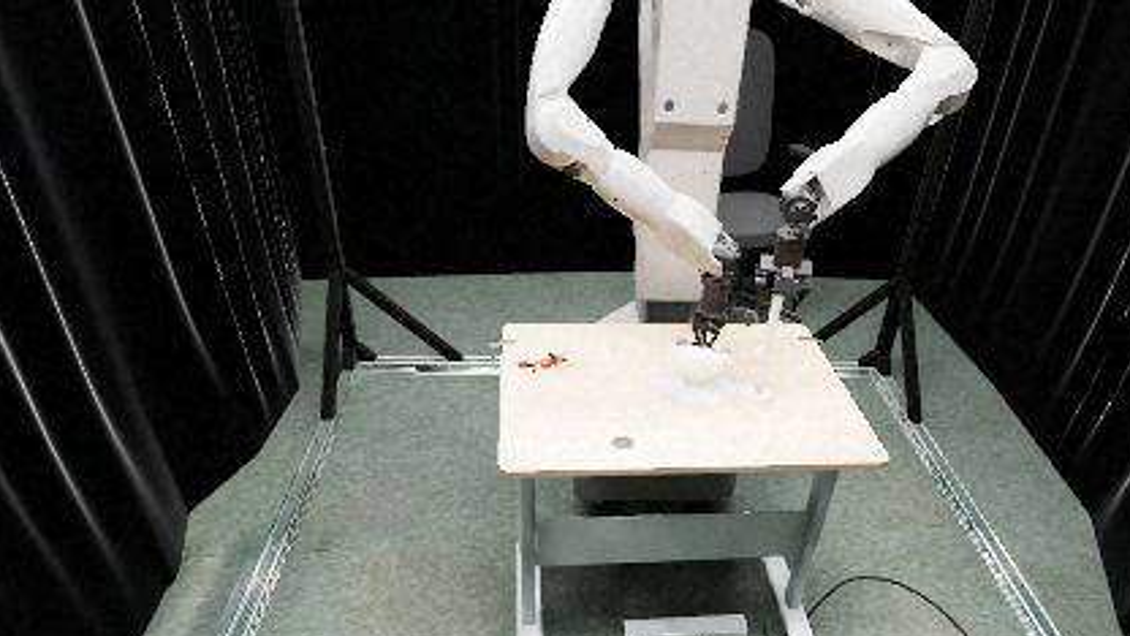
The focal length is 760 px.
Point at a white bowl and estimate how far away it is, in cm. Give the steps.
Pixel: (710, 371)
Endpoints: (668, 359), (727, 370)
Apparent size = √((727 − 668)² + (370 − 359)²) = 60 px
True size ≈ 13.1 cm
Distance = focal length × true size / apparent size = 760 × 13.1 / 60 = 165.9 cm
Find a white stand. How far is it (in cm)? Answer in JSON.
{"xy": [718, 395], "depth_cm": 170.2}
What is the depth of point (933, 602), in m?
2.099
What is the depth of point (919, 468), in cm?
260.3
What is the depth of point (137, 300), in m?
1.958
